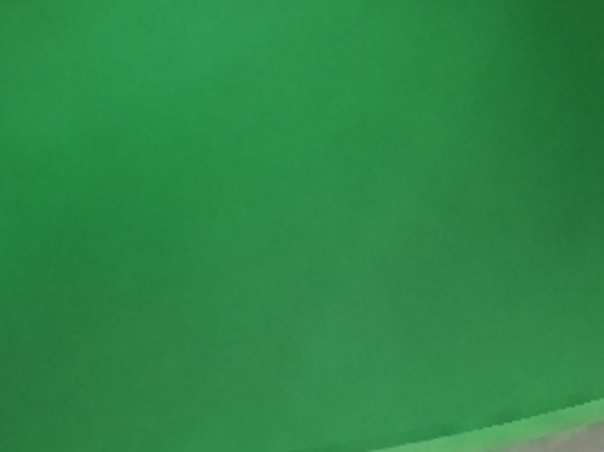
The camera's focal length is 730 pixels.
Prompt: Straight-line distance, the surface at 417,448 to the surface at 280,34? Round it. Tell me briefly.
Response: Estimated: 0.04 m.

Prompt: Depth of the surface at 280,34 from the viewer? Round it. Tell me briefly.
Response: The surface at 280,34 sits about 0.07 m away.

Prompt: Is the camera more than 0.026 m away from the surface at 591,182? True or false?
Response: True.

Prompt: Camera-to-surface at 159,166 range? Round it. Tell me briefly.
Response: I'd say 0.06 m.

Prompt: Distance of the surface at 329,110 from the lens? Round it. Tell me briefly.
Response: 0.06 m, roughly.

Prompt: What distance is the surface at 417,448 from the camera at? Round it. Tell me briefly.
Response: Looks like 0.06 m.

Prompt: In this picture, how far from the camera is the surface at 309,155? Round it. Tell me briefly.
Response: About 0.06 m from the camera.

Prompt: distance from camera to the surface at 329,189? Round it. Tell me briefly.
Response: Approximately 0.06 m.

